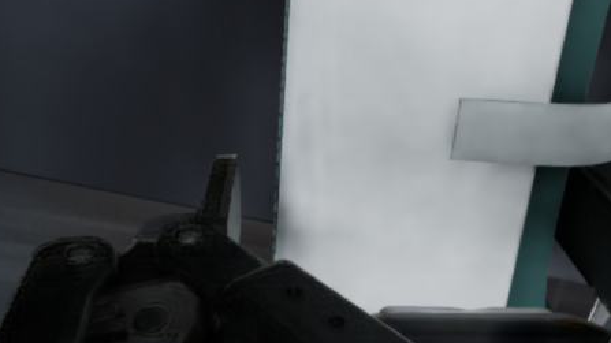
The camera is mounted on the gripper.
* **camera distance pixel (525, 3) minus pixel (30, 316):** 1.3 inches.
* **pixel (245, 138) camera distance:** 8.6 inches.
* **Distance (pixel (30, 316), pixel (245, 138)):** 5.3 inches.
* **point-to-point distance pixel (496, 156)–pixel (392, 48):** 1.3 inches.
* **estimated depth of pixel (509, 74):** 5.0 inches.
